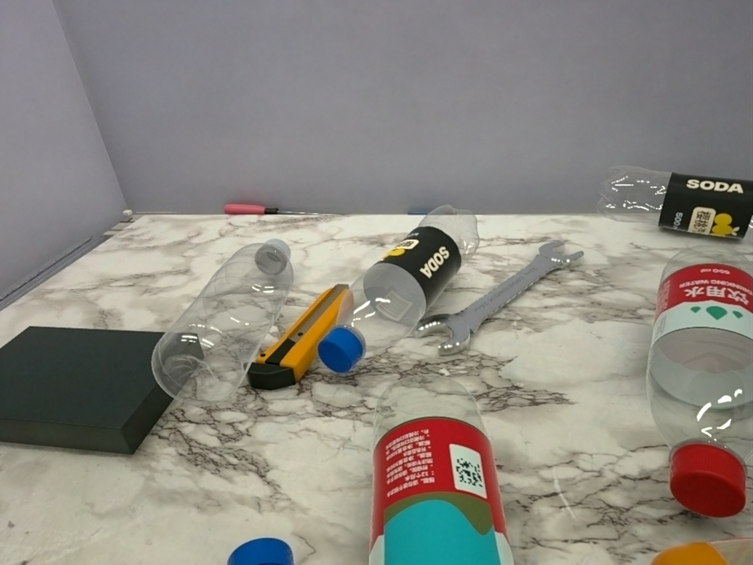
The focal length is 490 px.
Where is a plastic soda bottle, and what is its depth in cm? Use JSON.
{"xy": [419, 270], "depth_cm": 40.3}
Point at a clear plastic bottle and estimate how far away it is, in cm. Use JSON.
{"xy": [211, 332], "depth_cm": 32.5}
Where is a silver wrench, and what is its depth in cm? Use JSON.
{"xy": [462, 320], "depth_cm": 41.0}
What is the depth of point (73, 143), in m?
0.665
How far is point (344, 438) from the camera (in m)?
0.323
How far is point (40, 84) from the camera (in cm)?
61.4
